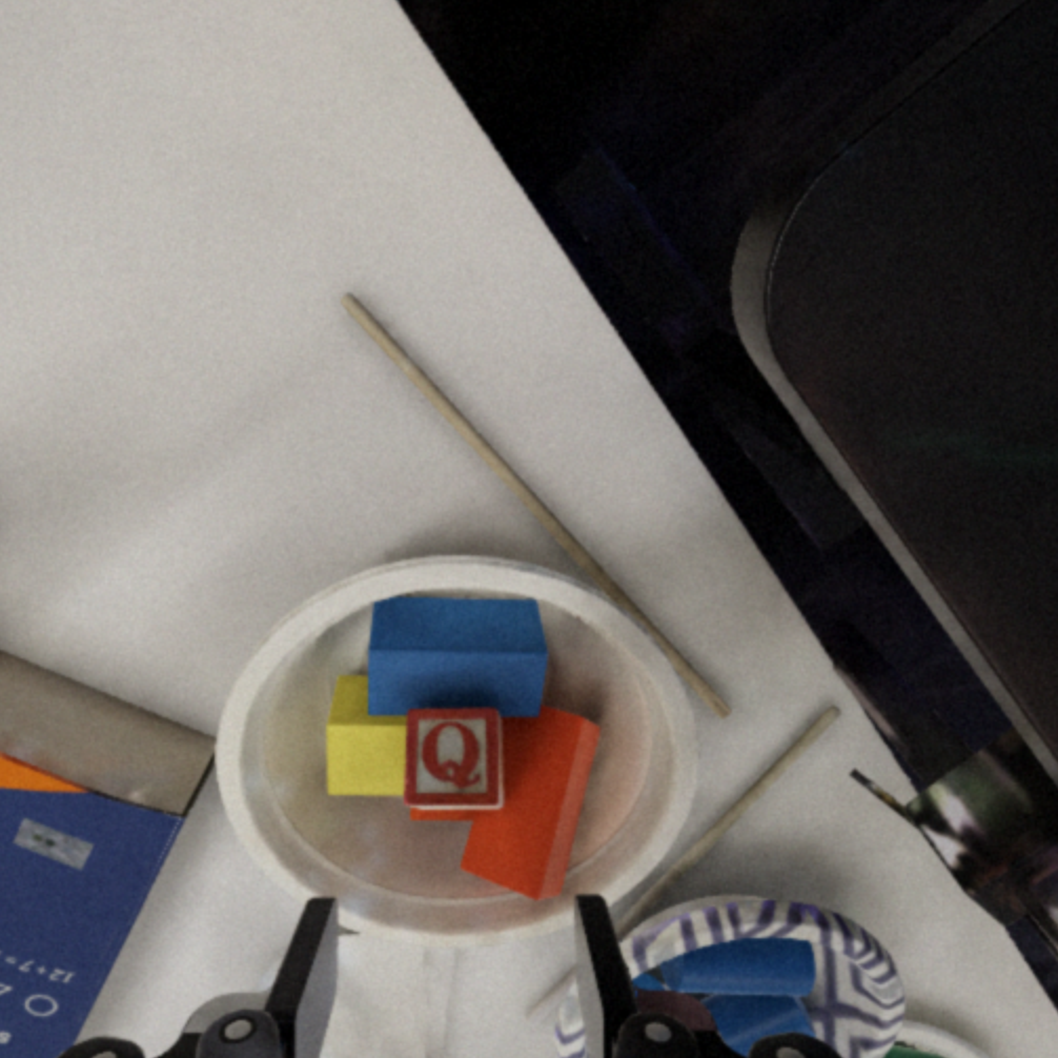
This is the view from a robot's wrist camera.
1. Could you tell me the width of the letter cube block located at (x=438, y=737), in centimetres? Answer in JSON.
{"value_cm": 3.1}
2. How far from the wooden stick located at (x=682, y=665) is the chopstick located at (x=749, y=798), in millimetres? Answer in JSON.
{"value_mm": 76}
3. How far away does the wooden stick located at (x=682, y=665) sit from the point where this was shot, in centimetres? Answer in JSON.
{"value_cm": 29.0}
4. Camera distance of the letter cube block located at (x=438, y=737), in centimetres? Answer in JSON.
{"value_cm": 23.9}
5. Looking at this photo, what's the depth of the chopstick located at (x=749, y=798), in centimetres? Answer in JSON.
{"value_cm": 31.5}
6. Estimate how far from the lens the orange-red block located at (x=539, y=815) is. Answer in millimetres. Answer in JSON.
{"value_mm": 252}
